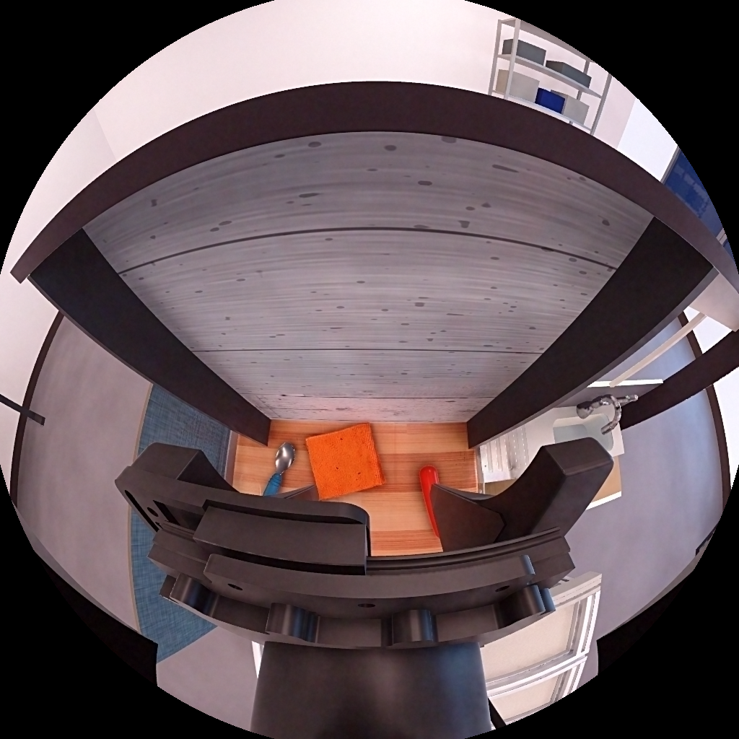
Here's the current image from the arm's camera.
In gripper terms, how much left/right and up/down until the tool tip points at the surface at <534, 372>, in millimetres? Answer in JSON. Use signs: + is left and down.
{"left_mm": -149, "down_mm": -41}
I'm teleoperating. How do I nudge the gripper in its own frame to get to the surface at <108, 275>, in millimetres? Answer in JSON. Count left and down and forward as positive.
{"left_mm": 170, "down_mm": -144, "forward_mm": 8}
Tell me the along-axis distance from the gripper's tips to the spoon located at <284, 457>. Report lengths in millimetres. Answer in JSON.
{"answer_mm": 183}
Horizontally speaking, is the spoon located at <284, 457> right of the tool tip? Answer in JSON.
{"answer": false}
Please estimate how far the orange folded cloth located at <351, 454> lies ahead of the gripper tips along its pointing axis. Report lengths in millimetres. Answer in JSON.
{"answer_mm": 183}
What depth does the camera see the surface at <534, 372> at, in millimetres? Answer in JSON.
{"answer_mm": 211}
